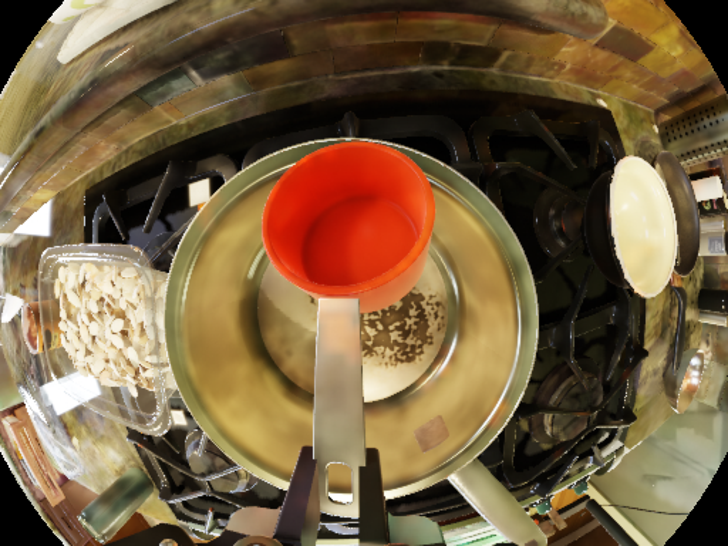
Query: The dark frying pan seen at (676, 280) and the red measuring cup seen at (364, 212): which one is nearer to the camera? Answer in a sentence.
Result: The red measuring cup is nearer.
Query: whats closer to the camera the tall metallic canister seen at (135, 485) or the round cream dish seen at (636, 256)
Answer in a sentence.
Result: The round cream dish is closer to the camera.
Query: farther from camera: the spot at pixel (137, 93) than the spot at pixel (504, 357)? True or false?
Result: true
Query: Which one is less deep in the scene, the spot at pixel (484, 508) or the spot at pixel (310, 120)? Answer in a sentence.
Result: The spot at pixel (484, 508) is closer.
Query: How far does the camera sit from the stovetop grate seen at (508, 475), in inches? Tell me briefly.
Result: Maybe 9.0 in.
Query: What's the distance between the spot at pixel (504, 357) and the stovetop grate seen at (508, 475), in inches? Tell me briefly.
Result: approx 9.1 in
